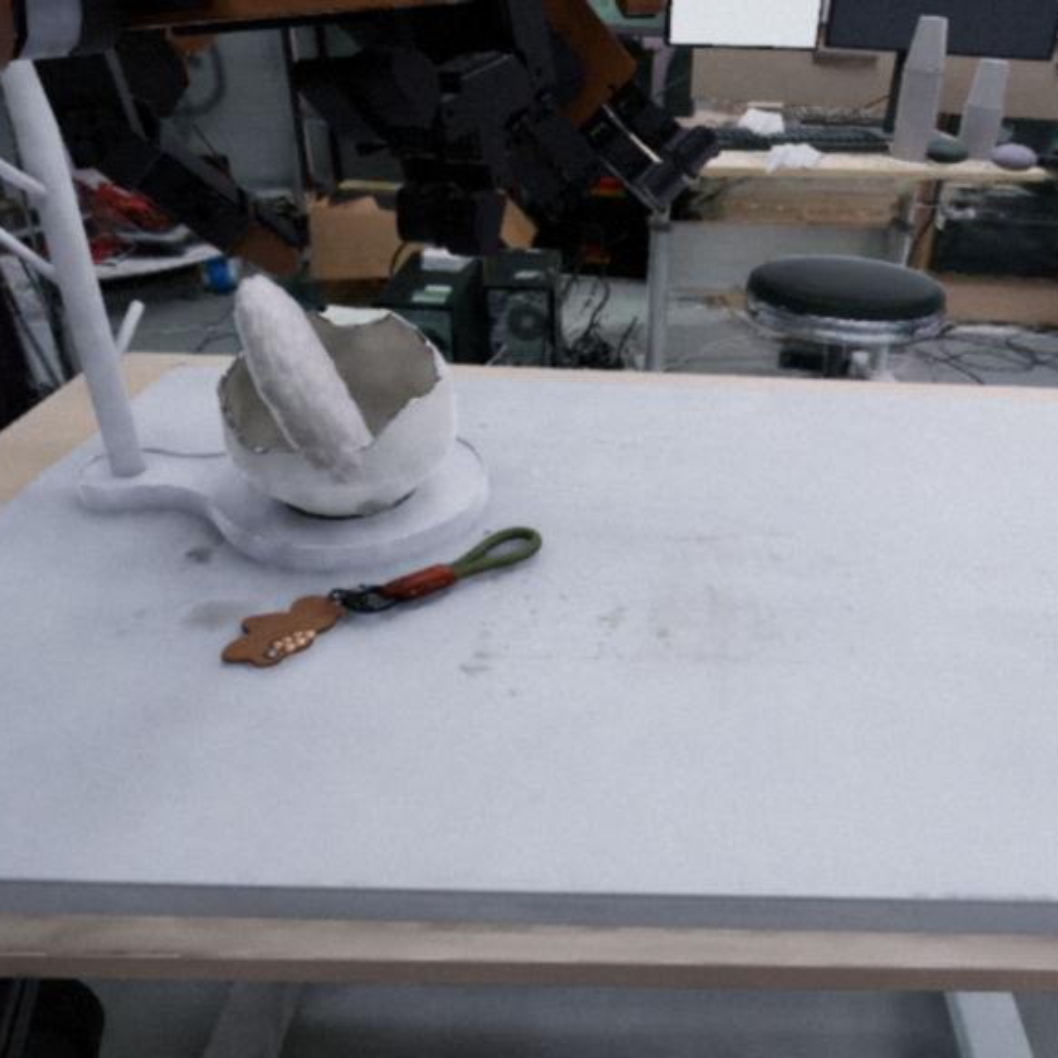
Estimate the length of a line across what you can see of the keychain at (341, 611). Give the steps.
Actual size: about 18.3 cm
Edge pixels: (220, 656), (541, 538)
Apparent size = sqrt((541 - 220)^2 + (656 - 538)^2) = 342 px
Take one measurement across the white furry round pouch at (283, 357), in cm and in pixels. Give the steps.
Actual size: about 11.8 cm
Edge pixels: (240, 281), (352, 476)
Apparent size = sqrt((352 - 240)^2 + (476 - 281)^2) = 225 px
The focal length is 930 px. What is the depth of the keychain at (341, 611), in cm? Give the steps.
Depth = focal length * actual size / apparent size = 930 * 18.3 / 342 = 49.8 cm
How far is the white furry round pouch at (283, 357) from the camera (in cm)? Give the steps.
Depth = focal length * actual size / apparent size = 930 * 11.8 / 225 = 48.8 cm
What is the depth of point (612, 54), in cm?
66.1
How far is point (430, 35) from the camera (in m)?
0.379
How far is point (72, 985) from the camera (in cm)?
82.8
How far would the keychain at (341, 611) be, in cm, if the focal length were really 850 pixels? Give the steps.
Depth = focal length * actual size / apparent size = 850 * 18.3 / 342 = 45.5 cm
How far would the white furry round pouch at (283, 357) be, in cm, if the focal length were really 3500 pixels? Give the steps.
Depth = focal length * actual size / apparent size = 3500 * 11.8 / 225 = 183.6 cm
